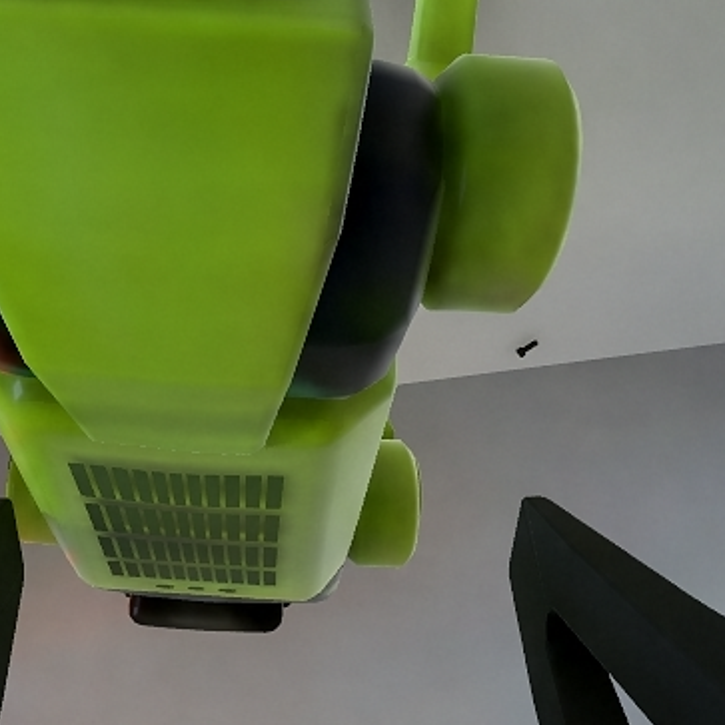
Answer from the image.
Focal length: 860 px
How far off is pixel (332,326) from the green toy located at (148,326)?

Approximately 0.6 inches.

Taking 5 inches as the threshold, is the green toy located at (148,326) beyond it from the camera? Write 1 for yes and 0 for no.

0

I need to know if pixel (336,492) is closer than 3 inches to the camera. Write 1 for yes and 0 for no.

0

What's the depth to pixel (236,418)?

Approximately 2.8 inches.

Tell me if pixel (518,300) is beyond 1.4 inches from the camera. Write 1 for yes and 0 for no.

1

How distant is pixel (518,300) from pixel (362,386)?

Approximately 0.6 inches.

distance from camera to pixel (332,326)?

Approximately 2.7 inches.

